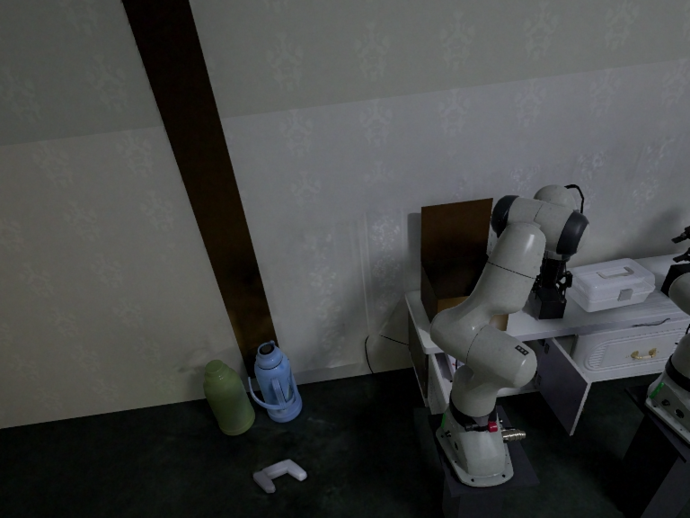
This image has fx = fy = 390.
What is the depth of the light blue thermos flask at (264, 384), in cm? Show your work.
Real size ~ 19.0 cm
Edge pixels: (249, 390), (293, 376)
Size in the image = sqrt((293 - 249)**2 + (390 - 376)**2) = 46 px
Distance from the camera = focal length * real size / size in the image = 390 * 19.0 / 46 = 161.1 cm
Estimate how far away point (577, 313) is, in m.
1.497
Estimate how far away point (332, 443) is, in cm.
165.5
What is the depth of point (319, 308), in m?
1.702
